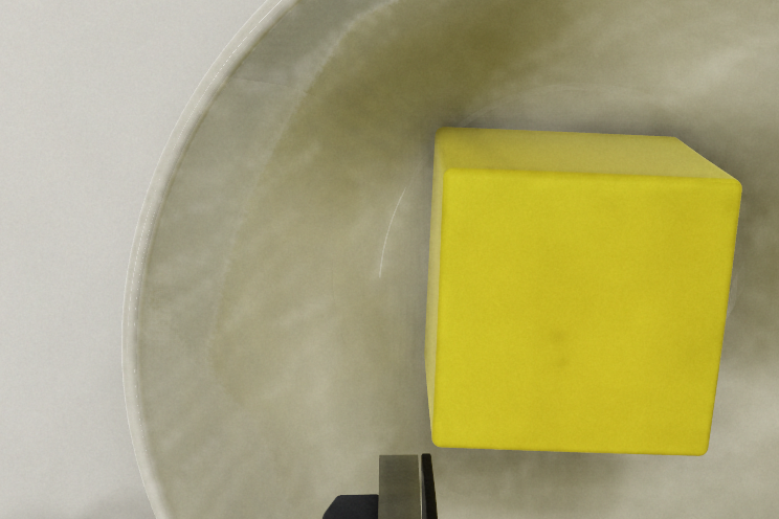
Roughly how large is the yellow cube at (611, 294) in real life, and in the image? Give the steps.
Physical size ≈ 5.2 cm
Opposite edges: (427, 286), (728, 300)
Size in the image = √((728 − 427)² + (300 − 286)²) = 301 px
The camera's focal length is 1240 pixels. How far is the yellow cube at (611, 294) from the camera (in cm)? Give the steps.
Distance from the camera = focal length × physical size ÷ size in the image = 1240 × 5.2 ÷ 301 = 21.4 cm
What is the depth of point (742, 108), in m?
0.240
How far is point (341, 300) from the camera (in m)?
0.252
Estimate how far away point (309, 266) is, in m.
0.243
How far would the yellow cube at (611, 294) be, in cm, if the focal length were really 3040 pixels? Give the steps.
Distance from the camera = focal length × physical size ÷ size in the image = 3040 × 5.2 ÷ 301 = 52.5 cm
